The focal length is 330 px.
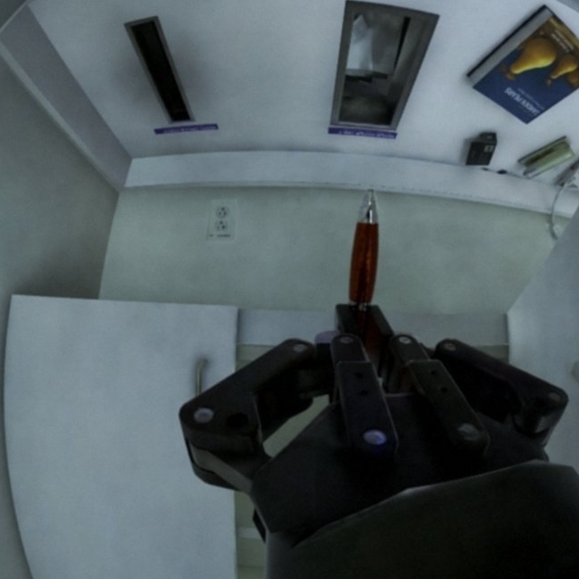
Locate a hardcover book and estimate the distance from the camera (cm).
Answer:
[555,70], 36.6 cm

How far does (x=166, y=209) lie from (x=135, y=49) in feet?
1.45

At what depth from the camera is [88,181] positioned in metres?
0.69

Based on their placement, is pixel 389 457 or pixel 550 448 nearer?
pixel 389 457

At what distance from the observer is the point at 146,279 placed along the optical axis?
78.9 centimetres

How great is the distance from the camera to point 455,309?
0.75 metres

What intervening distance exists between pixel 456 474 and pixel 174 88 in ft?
2.91

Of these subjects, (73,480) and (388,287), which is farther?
(388,287)

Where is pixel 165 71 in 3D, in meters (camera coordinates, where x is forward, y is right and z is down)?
(0.607, -0.296, -0.507)

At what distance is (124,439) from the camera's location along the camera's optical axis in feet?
1.29

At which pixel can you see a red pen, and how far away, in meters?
(360,267), 0.148 meters

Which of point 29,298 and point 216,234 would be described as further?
point 216,234

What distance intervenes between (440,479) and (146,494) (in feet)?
1.54

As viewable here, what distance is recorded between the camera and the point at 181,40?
1.527 ft

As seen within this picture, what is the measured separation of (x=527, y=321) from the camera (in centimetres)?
27.8

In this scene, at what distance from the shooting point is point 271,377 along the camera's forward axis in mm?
102

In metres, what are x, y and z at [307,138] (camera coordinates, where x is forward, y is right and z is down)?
(0.771, 0.044, -0.387)

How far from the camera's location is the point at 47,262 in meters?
0.57

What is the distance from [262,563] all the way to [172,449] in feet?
1.69
